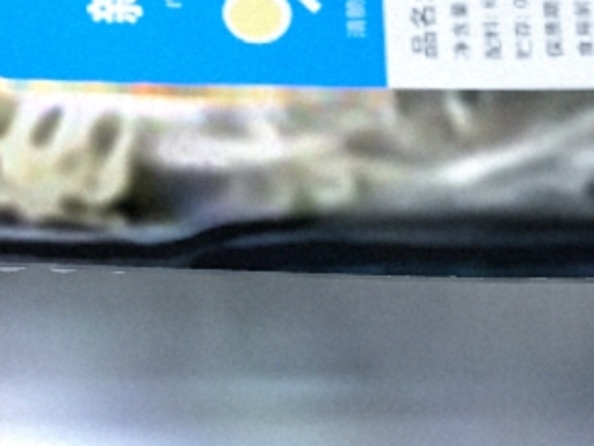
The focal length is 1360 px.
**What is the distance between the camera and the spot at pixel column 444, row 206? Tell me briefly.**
The camera is 0.202 m from the spot at pixel column 444, row 206.

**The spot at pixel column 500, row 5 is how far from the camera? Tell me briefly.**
About 0.202 m from the camera.

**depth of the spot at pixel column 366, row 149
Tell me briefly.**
Close to 0.200 m.

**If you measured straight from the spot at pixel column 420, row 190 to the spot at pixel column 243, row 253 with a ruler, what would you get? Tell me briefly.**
Looks like 0.028 m.

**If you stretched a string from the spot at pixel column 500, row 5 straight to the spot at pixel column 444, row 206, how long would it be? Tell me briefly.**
They're about 0.031 m apart.

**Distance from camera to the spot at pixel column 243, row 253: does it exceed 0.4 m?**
no

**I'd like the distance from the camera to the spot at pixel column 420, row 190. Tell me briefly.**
About 0.201 m from the camera.

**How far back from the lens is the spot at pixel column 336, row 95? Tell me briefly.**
Looks like 0.200 m.

